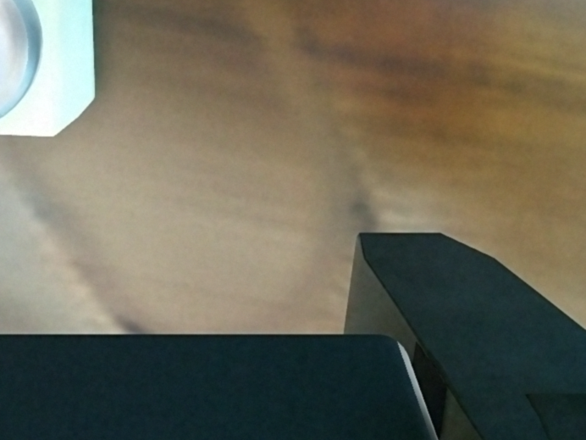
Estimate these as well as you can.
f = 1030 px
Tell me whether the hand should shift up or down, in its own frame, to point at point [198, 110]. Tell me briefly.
Go down.
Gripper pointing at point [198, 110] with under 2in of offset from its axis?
yes
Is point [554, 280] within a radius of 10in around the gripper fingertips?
yes
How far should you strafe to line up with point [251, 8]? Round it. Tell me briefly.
1in right to line up with point [251, 8].
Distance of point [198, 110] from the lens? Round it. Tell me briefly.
Somewhere near 9in.
